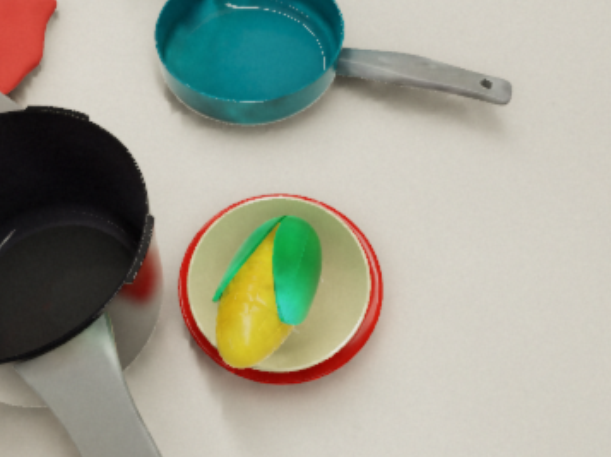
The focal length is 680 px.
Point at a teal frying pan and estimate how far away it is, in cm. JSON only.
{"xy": [237, 17], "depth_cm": 45.1}
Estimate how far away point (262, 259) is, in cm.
28.8
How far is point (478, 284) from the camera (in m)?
0.34
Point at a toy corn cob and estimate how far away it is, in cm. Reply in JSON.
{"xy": [272, 259], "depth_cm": 28.5}
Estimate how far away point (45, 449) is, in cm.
30.3
